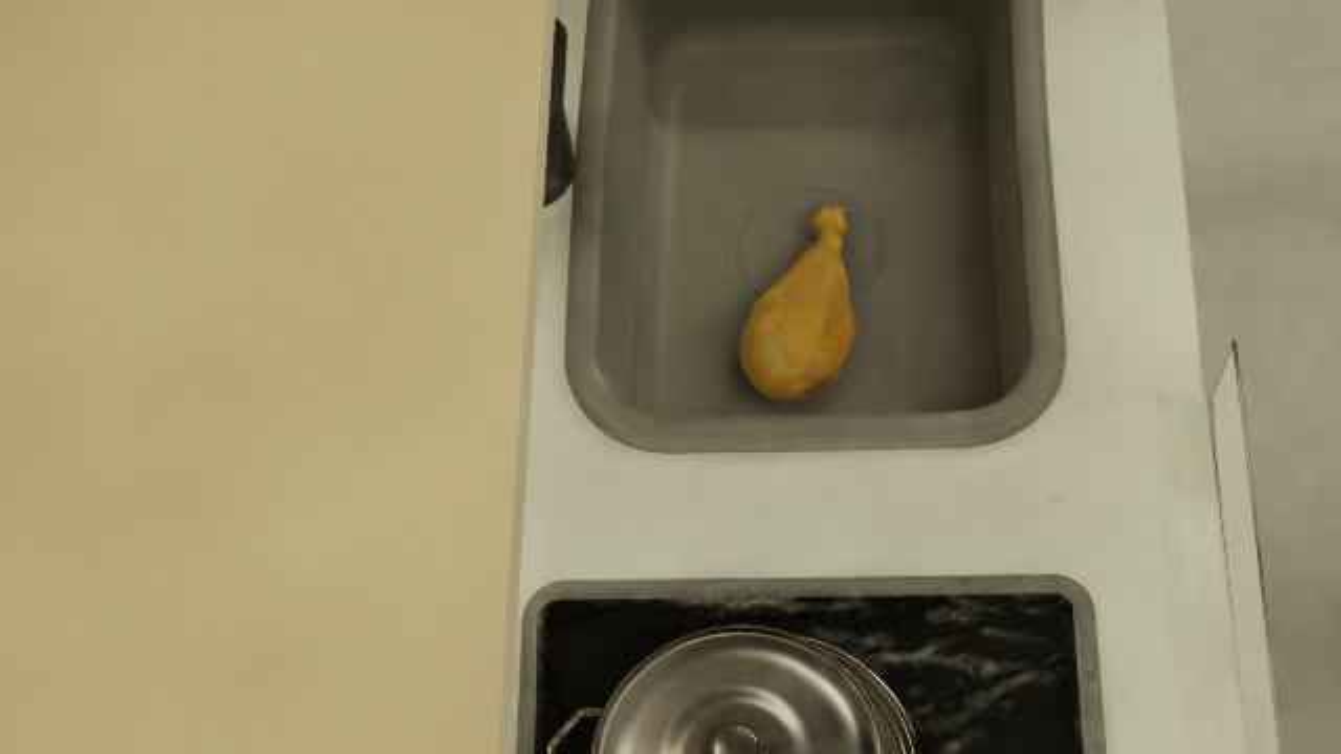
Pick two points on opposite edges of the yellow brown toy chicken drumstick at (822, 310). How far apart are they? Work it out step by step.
Actual size ≈ 3.7 cm
Edges: (773, 285), (856, 327)
Apparent size = √((856 - 773)² + (327 - 285)²) = 93 px
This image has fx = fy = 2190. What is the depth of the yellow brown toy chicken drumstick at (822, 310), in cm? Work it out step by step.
Depth = focal length · actual size / apparent size = 2190 · 3.7 / 93 = 87.1 cm
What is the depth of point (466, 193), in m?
0.324
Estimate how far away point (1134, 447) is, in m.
0.771
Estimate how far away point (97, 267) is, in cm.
32.3
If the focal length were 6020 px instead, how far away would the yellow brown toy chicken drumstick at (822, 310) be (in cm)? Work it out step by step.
Depth = focal length · actual size / apparent size = 6020 · 3.7 / 93 = 239.5 cm
